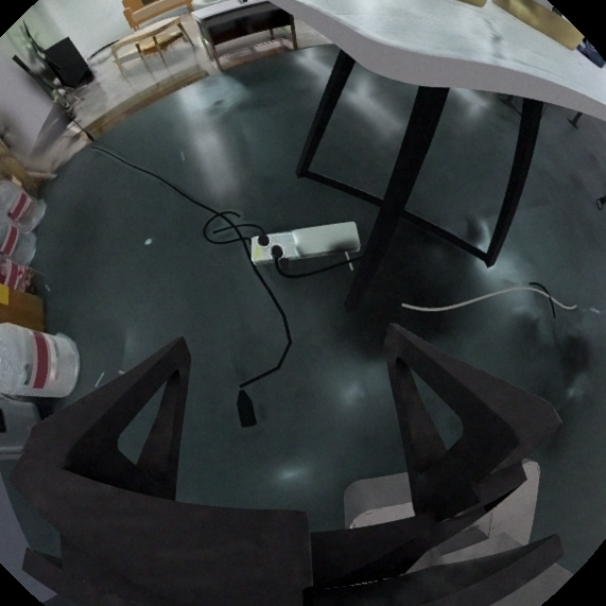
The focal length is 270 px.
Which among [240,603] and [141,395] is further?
[141,395]

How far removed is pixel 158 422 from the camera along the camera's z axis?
90mm

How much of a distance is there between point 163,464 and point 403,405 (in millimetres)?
96

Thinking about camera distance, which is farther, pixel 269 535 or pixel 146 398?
pixel 146 398

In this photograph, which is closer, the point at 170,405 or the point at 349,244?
the point at 170,405

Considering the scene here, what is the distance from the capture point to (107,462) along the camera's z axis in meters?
0.049

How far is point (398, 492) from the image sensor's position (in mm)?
487

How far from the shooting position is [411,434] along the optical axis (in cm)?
8.9

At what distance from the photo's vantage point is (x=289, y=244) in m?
0.830

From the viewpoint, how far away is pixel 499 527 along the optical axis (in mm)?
370

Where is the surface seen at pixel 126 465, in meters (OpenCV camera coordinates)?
(-0.050, 0.047, 0.057)

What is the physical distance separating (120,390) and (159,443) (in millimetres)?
37

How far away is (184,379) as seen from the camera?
0.105 m

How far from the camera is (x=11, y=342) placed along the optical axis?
0.489 m

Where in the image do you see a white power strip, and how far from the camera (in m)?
(292,239), 0.835 m

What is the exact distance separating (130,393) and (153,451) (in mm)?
37

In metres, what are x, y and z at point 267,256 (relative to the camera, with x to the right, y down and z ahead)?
(-0.108, -0.144, 0.824)
